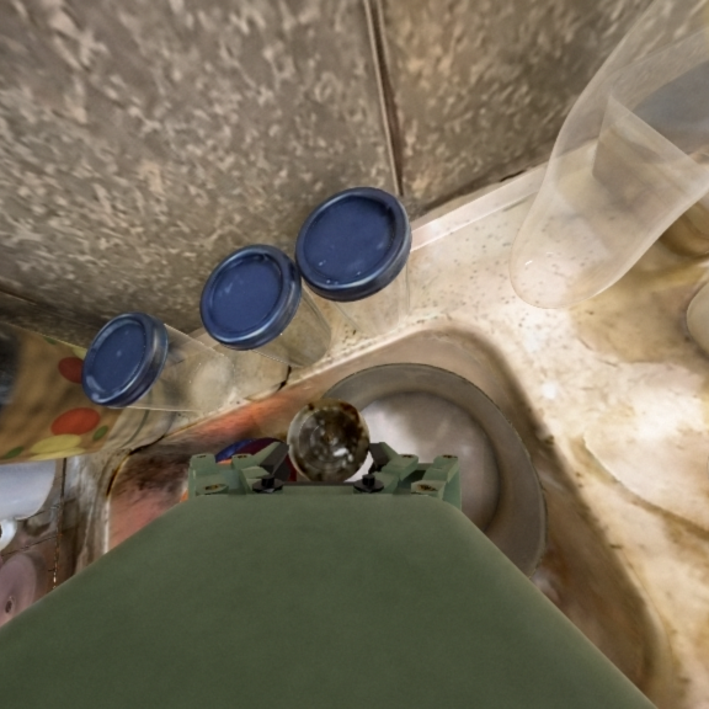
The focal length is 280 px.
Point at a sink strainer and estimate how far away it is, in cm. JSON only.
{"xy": [321, 437], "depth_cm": 19.8}
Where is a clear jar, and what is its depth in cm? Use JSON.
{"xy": [186, 388], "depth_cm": 25.4}
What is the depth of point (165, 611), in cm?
3.9
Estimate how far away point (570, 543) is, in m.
0.233
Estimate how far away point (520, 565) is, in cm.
17.7
